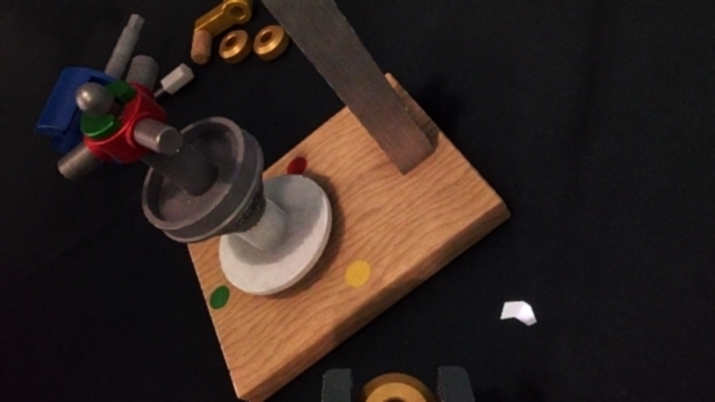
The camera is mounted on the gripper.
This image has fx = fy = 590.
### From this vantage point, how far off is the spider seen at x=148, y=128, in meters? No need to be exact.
About 0.20 m from the camera.

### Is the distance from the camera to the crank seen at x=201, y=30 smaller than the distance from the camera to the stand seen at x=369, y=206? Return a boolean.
false

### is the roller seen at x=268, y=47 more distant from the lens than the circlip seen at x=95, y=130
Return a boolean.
true

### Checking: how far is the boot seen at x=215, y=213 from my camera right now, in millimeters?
Estimated at 230 mm.

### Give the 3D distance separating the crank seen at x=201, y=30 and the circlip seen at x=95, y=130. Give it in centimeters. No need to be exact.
Around 27 cm.

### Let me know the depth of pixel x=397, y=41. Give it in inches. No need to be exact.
It's about 14 in away.

